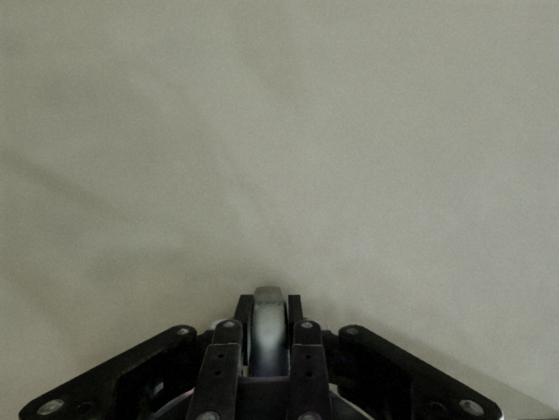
Question: Along the viewing direction, how far away is the spot at pixel (382, 393)? No need to be exact. Tell me briefly.
Answer: The camera is 0.10 m from the spot at pixel (382, 393).

Question: Give the depth of the spot at pixel (189, 376) relative to the camera. No need to be exact. Tell me briefly.
Answer: The camera is 0.12 m from the spot at pixel (189, 376).

Question: Estimate, in the real 3D scene, the distance from the spot at pixel (295, 141) to the spot at pixel (189, 376). No need to be exact. Tell me briefly.
Answer: I'd say 0.20 m.

Question: Of the spot at pixel (57, 225) and the spot at pixel (448, 104), which is a longer way from the camera? Tell me briefly.
Answer: It's the spot at pixel (448, 104).

Question: The spot at pixel (473, 165) nearer to the lens than the spot at pixel (43, 255)?
Answer: No

Question: Depth to the spot at pixel (295, 141), please. No need to be exact. Tell me briefly.
Answer: Approximately 0.27 m.

